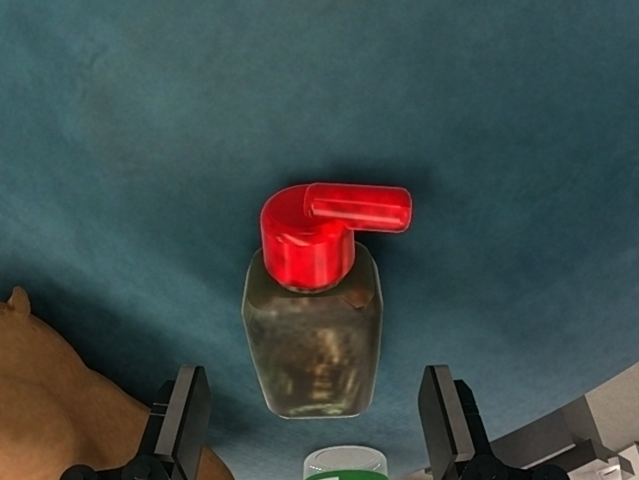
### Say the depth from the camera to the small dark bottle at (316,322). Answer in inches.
approximately 5.0 in

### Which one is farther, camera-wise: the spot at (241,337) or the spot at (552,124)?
the spot at (241,337)

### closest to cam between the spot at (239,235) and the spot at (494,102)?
the spot at (494,102)

